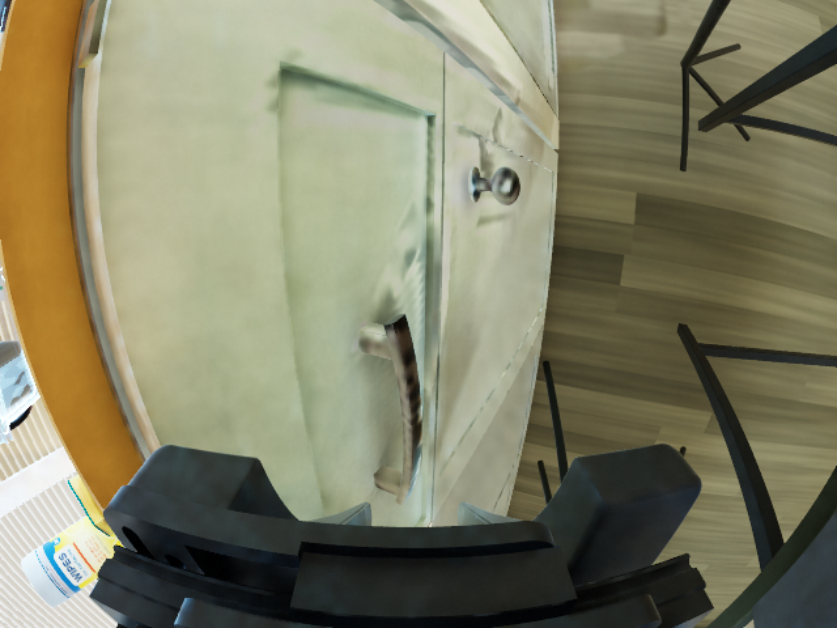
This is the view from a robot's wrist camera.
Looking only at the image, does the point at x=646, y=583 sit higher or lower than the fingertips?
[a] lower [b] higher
a
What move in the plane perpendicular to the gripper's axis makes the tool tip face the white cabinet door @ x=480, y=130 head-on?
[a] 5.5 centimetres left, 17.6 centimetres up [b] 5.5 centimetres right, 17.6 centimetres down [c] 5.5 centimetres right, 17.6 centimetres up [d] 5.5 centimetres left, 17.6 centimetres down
c
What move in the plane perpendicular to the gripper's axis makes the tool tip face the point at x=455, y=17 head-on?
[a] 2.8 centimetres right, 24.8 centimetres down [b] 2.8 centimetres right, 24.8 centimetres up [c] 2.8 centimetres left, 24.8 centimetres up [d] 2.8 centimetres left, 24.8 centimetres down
b
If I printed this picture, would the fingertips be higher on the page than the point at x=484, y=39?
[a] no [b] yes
a
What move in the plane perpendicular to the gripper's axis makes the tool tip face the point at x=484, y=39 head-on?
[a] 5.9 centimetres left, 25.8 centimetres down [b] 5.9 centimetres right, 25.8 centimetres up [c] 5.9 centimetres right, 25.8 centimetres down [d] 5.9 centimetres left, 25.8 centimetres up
b
